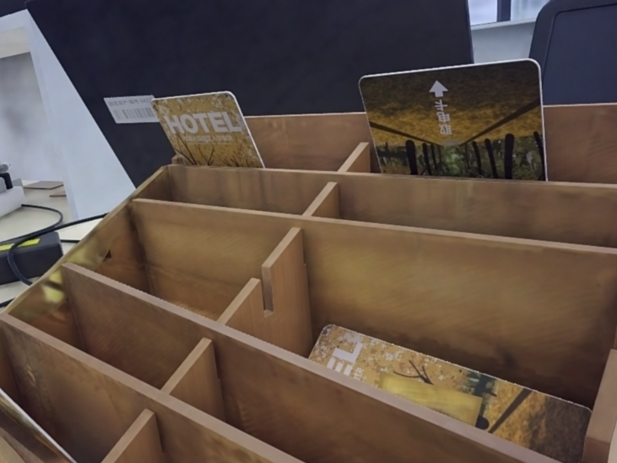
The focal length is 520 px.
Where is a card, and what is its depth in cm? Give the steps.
Location: (439, 111)
Edges: (370, 130), (543, 119)
Size in pixels = √((543 − 370)² + (130 − 119)²) = 173 px
Real size ≈ 5.3 cm
Depth = focal length × real size / size in pixels = 520 × 5.3 / 173 = 15.9 cm
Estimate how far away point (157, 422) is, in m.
0.143
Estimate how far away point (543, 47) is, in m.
1.192
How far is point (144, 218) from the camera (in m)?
0.240
